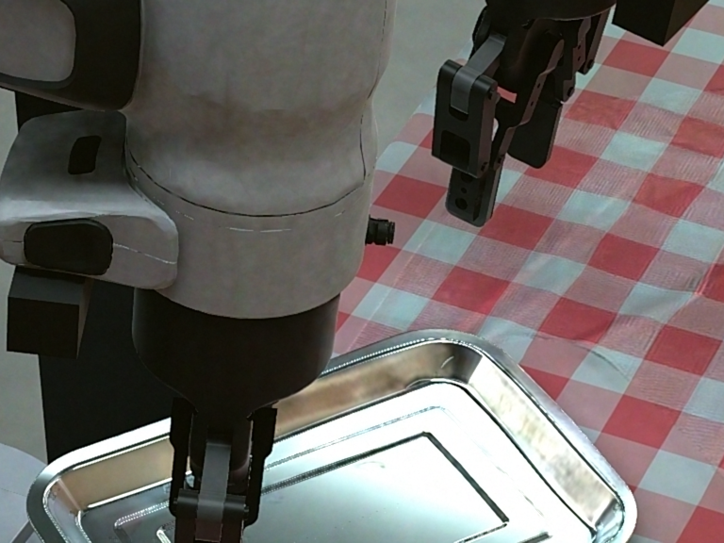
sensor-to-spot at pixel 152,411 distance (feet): 5.3
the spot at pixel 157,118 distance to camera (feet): 2.9
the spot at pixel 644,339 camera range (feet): 4.4
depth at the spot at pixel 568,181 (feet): 4.7
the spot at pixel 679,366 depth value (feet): 4.3
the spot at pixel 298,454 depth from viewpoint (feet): 4.1
